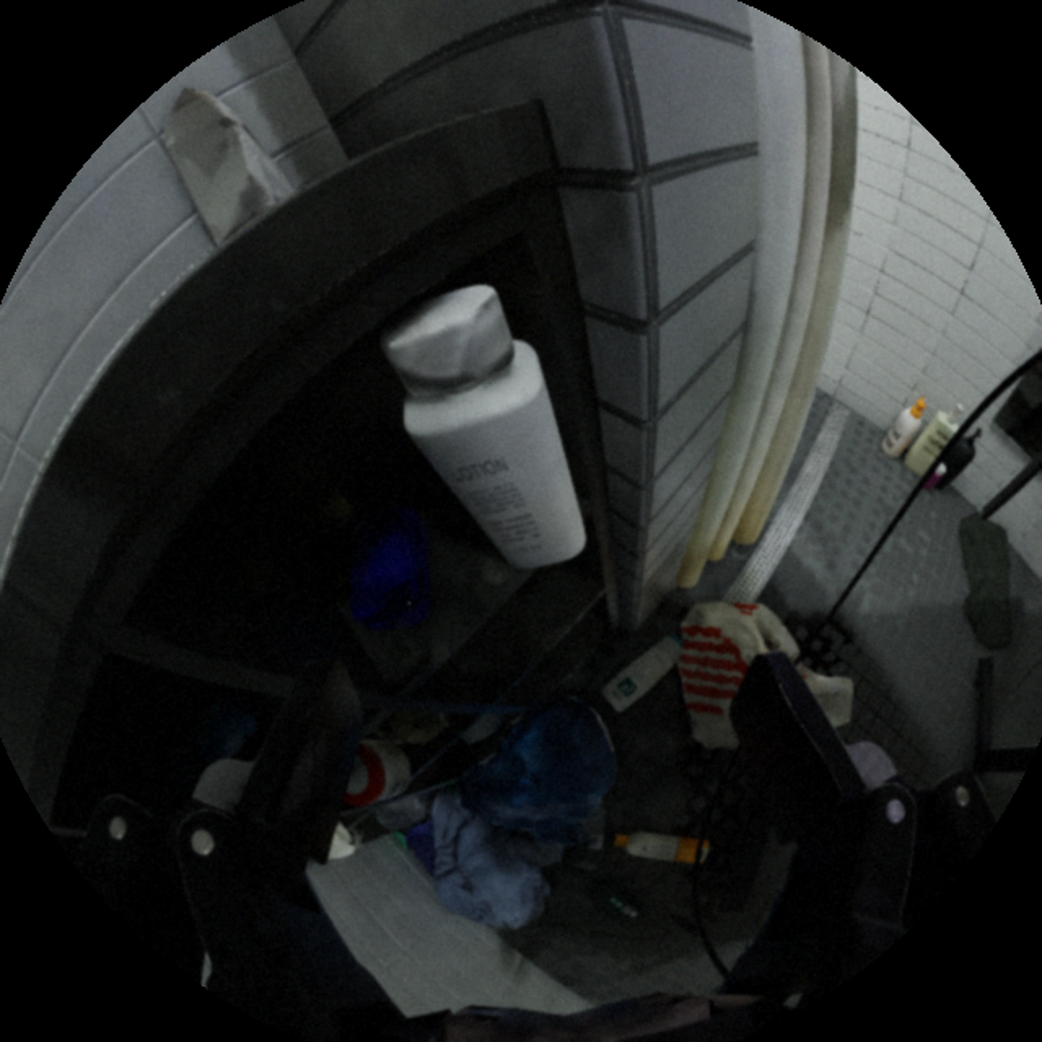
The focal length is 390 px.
The real width of the white bottle @ column 445, row 344 is roughly 65mm.
From the viewpoint of this photo, the blue plastic bag @ column 546, row 751 is 590mm away.
Going straight from the white bottle @ column 445, row 344 to the crumpled blue-grey cloth @ column 481, row 857 covers 893mm.
